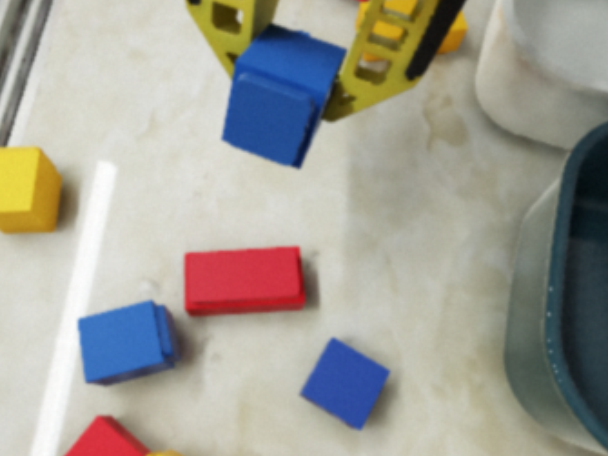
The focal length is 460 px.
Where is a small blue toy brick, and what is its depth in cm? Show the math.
Pixel: (342, 371)
Endpoints: (314, 366), (375, 402)
Size in the image = √((375 - 314)² + (402 - 366)²) = 71 px
True size ≈ 3.3 cm
Distance = focal length · true size / size in the image = 460 · 3.3 / 71 = 21.4 cm
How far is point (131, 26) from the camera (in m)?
0.334
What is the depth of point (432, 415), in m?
0.235
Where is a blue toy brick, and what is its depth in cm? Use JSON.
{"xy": [273, 113], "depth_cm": 15.1}
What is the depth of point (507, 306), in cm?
25.3
